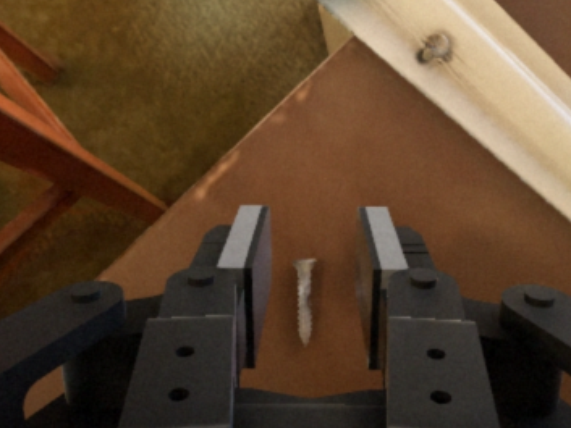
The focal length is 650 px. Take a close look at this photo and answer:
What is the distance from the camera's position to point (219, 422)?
71 mm

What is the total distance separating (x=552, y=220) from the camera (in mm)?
190

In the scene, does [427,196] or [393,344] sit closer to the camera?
[393,344]

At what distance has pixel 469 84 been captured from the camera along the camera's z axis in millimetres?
192

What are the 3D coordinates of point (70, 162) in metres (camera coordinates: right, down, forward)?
(-0.195, -0.047, 0.598)

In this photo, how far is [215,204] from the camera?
19.3 centimetres

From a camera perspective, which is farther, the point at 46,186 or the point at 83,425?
the point at 46,186

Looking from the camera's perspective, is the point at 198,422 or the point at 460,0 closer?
the point at 198,422

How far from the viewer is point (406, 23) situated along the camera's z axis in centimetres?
19.3

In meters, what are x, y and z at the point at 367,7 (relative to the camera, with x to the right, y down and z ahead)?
(0.025, -0.063, 0.198)

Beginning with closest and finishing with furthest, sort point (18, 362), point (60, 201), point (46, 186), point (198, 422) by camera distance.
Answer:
1. point (198, 422)
2. point (18, 362)
3. point (60, 201)
4. point (46, 186)

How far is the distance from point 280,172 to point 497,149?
0.065m

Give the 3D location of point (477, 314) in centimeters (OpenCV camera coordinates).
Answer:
(3.3, 1.7, 11.2)

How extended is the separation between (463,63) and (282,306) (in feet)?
0.290

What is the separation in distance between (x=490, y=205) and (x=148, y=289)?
0.340 feet

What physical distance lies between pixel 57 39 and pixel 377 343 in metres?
1.059

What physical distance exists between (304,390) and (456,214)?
68 mm

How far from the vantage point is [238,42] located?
3.442 feet

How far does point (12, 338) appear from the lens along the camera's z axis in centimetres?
9.7

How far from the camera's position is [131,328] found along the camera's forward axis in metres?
0.109

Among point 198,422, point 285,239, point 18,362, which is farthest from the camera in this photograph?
point 285,239

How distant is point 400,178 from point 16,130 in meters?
0.383

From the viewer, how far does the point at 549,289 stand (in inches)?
4.18
